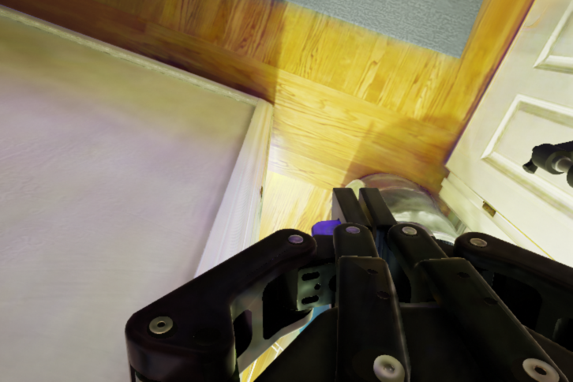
Q1. Tell me the sideways distance I'd have to cover to line up with the spot at (542, 153).
A1. 23.5 cm right

Q2. Along the line the hand is pointing, how far ahead of the fingertips does the spot at (542, 153) lie?
A2. 23.8 cm

